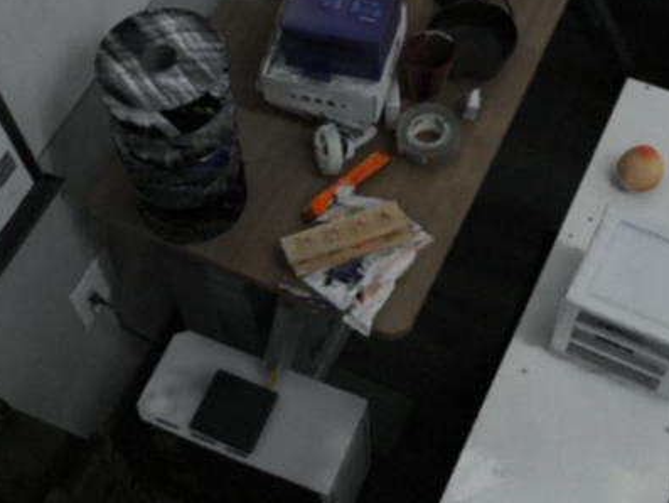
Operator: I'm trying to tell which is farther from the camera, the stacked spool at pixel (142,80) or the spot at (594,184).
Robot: spot at (594,184)
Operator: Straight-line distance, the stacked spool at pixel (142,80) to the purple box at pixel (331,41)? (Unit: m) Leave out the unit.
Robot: 0.39
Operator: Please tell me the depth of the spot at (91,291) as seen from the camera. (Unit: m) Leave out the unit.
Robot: 2.21
